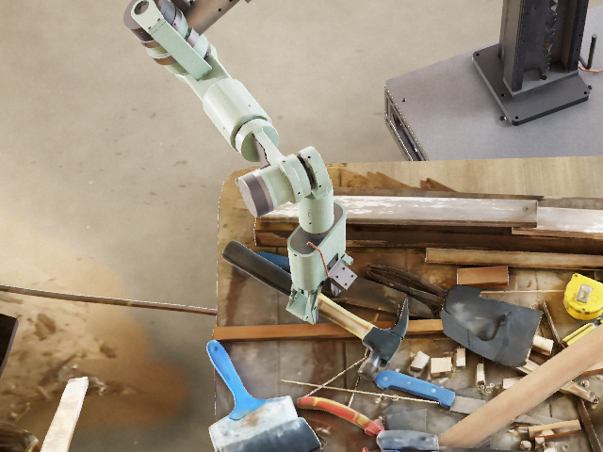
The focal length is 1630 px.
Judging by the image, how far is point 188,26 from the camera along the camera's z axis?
2211mm

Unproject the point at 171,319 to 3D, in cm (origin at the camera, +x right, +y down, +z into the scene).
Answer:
(-27.0, 19.4, 336.9)

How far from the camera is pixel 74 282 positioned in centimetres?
342.7

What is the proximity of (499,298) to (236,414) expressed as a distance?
42.5 cm

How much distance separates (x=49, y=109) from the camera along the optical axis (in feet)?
12.086

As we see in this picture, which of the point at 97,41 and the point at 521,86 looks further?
the point at 97,41

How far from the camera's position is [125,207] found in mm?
3528

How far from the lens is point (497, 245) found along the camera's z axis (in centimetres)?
239.8

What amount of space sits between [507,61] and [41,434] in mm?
1170

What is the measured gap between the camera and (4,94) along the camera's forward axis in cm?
371.3

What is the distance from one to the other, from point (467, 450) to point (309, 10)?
1.807 m

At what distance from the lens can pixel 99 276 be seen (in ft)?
11.265

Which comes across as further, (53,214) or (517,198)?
(53,214)

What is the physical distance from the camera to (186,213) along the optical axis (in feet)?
11.528

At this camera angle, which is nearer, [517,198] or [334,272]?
[334,272]

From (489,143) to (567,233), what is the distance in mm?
790

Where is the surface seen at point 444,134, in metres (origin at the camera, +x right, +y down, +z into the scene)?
(0.276, -0.177, 3.145)
